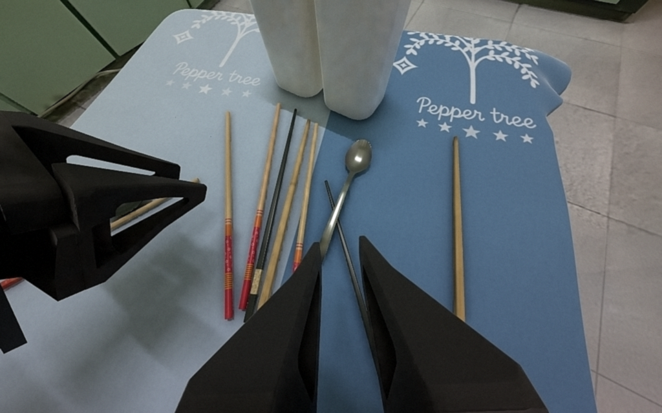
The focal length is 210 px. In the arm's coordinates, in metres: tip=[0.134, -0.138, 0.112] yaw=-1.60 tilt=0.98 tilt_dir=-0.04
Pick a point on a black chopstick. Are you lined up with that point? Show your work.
Black chopstick: pixel (357, 295)
Spot straight below the gripper: (339, 265)
Gap right in the picture ≈ 0.014 m
Gap up in the picture ≈ -0.026 m
Picture right, in the arm's axes = (cos(yaw), sin(yaw)) = (cos(-1.60), sin(-1.60)) = (-0.029, -1.000)
Picture up, in the arm's axes = (-sin(yaw), cos(yaw)) = (1.000, -0.029)
Move = gap right × picture right + gap up × picture up = 0.014 × (-0.029, -1.000) + (-0.026) × (1.000, -0.029) = (-0.026, -0.013) m
Goal = tip + move = (0.134, -0.138) + (-0.026, -0.013) = (0.108, -0.151) m
Length of the move = √((-0.026)² + (-0.013)²) = 0.029 m
Lined up (within 0.02 m)? 0.029 ≥ 0.02, so no
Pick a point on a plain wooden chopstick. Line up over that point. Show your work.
Plain wooden chopstick: pixel (456, 224)
Spot straight below the gripper: (339, 265)
Gap right in the picture ≈ 0.111 m
Gap up in the picture ≈ 0.030 m
Picture right, in the arm's axes = (cos(yaw), sin(yaw)) = (cos(-1.60), sin(-1.60)) = (-0.029, -1.000)
Picture up, in the arm's axes = (-sin(yaw), cos(yaw)) = (1.000, -0.029)
Move = gap right × picture right + gap up × picture up = 0.111 × (-0.029, -1.000) + 0.030 × (1.000, -0.029) = (0.027, -0.112) m
Goal = tip + move = (0.134, -0.138) + (0.027, -0.112) = (0.161, -0.250) m
Length of the move = √(0.027² + (-0.112)²) = 0.115 m
Lined up to begin with (within 0.02 m)? 0.115 ≥ 0.02, so no
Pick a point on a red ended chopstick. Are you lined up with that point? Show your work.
Red ended chopstick: pixel (227, 313)
Spot straight below the gripper: (339, 265)
Gap right in the picture ≈ -0.094 m
Gap up in the picture ≈ -0.035 m
Picture right, in the arm's axes = (cos(yaw), sin(yaw)) = (cos(-1.60), sin(-1.60)) = (-0.029, -1.000)
Picture up, in the arm's axes = (-sin(yaw), cos(yaw)) = (1.000, -0.029)
Move = gap right × picture right + gap up × picture up = -0.094 × (-0.029, -1.000) + (-0.035) × (1.000, -0.029) = (-0.032, 0.095) m
Goal = tip + move = (0.134, -0.138) + (-0.032, 0.095) = (0.102, -0.043) m
Length of the move = √((-0.032)² + 0.095²) = 0.100 m
Lined up (within 0.02 m)? 0.100 ≥ 0.02, so no
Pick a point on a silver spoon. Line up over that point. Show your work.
Silver spoon: pixel (362, 151)
Spot straight below the gripper: (339, 265)
Gap right in the picture ≈ 0.033 m
Gap up in the picture ≈ 0.120 m
Picture right, in the arm's axes = (cos(yaw), sin(yaw)) = (cos(-1.60), sin(-1.60)) = (-0.029, -1.000)
Picture up, in the arm's axes = (-sin(yaw), cos(yaw)) = (1.000, -0.029)
Move = gap right × picture right + gap up × picture up = 0.033 × (-0.029, -1.000) + 0.120 × (1.000, -0.029) = (0.119, -0.036) m
Goal = tip + move = (0.134, -0.138) + (0.119, -0.036) = (0.253, -0.174) m
Length of the move = √(0.119² + (-0.036)²) = 0.124 m
Lined up to begin with (within 0.02 m)? 0.124 ≥ 0.02, so no
